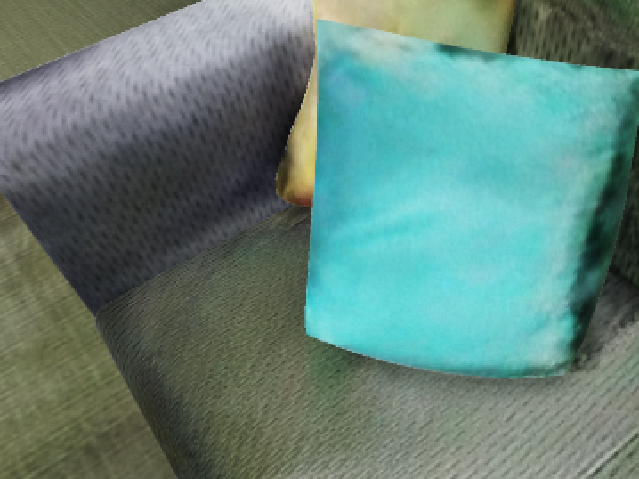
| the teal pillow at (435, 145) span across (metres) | 0.291 |
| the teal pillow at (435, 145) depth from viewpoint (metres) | 0.534 |
